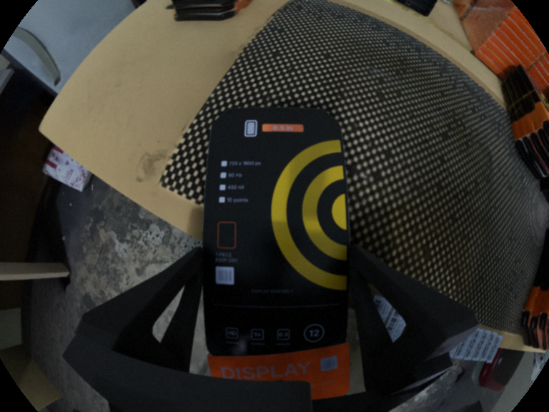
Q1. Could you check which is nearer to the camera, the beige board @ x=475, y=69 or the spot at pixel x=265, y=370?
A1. The spot at pixel x=265, y=370

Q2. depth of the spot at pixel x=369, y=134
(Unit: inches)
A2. ~5.7 inches

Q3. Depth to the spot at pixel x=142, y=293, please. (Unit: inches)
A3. ~2.5 inches

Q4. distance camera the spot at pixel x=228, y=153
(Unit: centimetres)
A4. ~12.7 centimetres

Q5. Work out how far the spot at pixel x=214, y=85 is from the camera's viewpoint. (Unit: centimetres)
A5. ~15.5 centimetres

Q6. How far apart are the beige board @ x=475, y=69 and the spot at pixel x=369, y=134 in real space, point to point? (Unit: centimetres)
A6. ~28.4 centimetres

